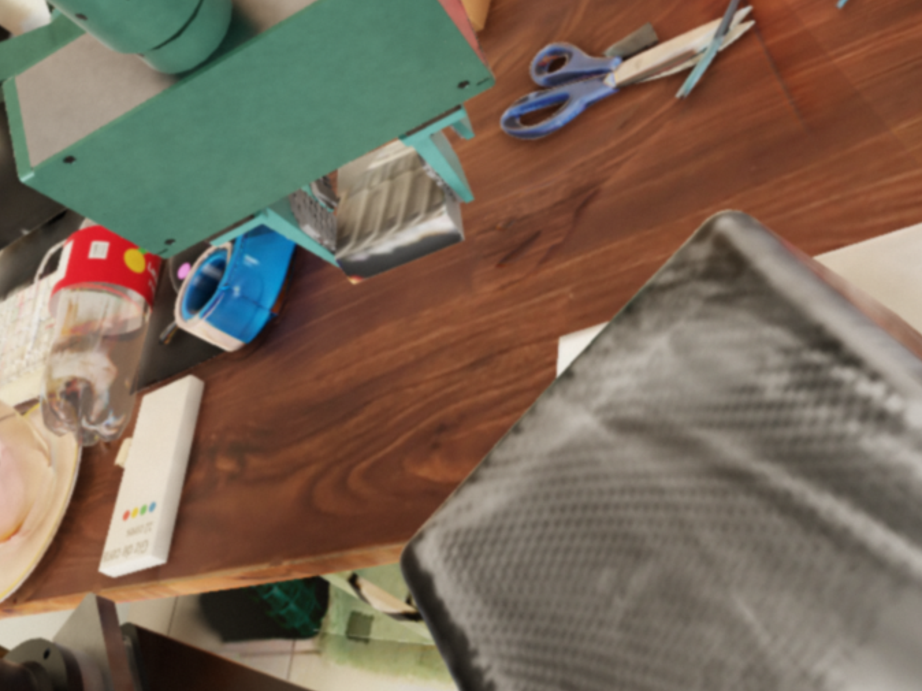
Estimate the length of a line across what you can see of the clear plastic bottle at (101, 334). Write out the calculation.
True size ≈ 9.0 cm
Endpoints: (56, 326), (143, 342)
Size in pixels = sqrt((143 - 56)^2 + (342 - 326)^2) = 88 px
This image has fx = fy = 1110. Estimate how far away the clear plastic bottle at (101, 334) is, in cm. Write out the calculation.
Distance = focal length * true size / size in pixels = 1110 * 9.0 / 88 = 113.5 cm
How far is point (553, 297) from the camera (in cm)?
71.5
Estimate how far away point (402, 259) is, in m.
0.488
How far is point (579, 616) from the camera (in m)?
0.225
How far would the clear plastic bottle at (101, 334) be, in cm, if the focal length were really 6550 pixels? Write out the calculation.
Distance = focal length * true size / size in pixels = 6550 * 9.0 / 88 = 669.9 cm
